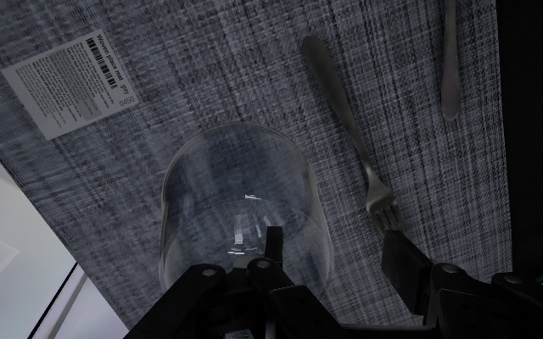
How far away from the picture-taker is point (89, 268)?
249mm

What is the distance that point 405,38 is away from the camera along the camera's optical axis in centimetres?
21.7

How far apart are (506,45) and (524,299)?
196 millimetres

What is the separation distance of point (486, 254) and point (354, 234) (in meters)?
0.128

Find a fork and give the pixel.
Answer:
(325, 72)

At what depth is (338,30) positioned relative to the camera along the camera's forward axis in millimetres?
210

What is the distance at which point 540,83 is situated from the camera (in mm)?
244

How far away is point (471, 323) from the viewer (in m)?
0.085

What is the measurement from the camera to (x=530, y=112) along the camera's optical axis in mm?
252

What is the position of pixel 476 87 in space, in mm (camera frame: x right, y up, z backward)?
(145, 58, -237)

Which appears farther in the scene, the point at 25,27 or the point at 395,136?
the point at 395,136

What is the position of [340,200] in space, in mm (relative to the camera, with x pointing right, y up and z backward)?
(53, -24, -256)

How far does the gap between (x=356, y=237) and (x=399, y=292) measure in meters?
0.128

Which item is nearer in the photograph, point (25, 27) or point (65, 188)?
point (25, 27)

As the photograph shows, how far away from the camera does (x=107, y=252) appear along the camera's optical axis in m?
0.246

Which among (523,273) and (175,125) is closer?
(175,125)

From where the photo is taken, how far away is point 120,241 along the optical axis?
0.244 meters
